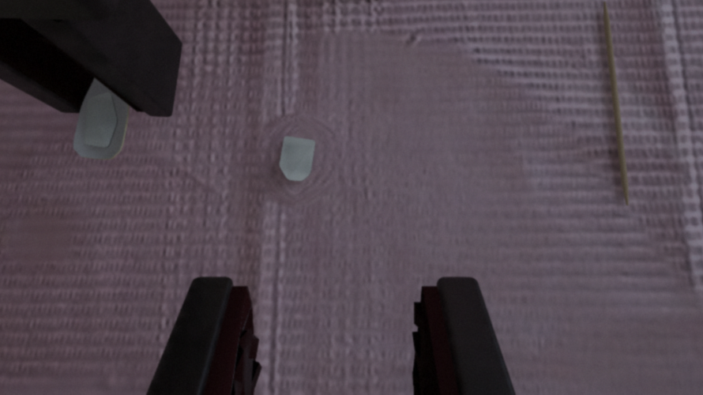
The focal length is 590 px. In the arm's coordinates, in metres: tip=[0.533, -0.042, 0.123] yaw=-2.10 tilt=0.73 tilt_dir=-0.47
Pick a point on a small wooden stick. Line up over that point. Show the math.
Small wooden stick: pixel (612, 78)
Spot straight below the gripper: (357, 314)
Gap right in the picture: about 0.074 m
Gap up in the picture: about 0.067 m
Picture right, in the arm's axes = (cos(yaw), sin(yaw)) = (cos(-2.10), sin(-2.10)) = (-0.505, -0.863)
Picture up, in the arm's axes = (-sin(yaw), cos(yaw)) = (0.863, -0.505)
Move = gap right * picture right + gap up * picture up = 0.074 * (-0.505, -0.863) + 0.067 * (0.863, -0.505) = (0.020, -0.098) m
New position = tip + move = (0.533, -0.042) + (0.020, -0.098) = (0.553, -0.140) m
Length of the move = sqrt(0.020^2 + (-0.098)^2) = 0.100 m
Lined up before the move (within 0.02 m)? 0.100 >= 0.02, so no
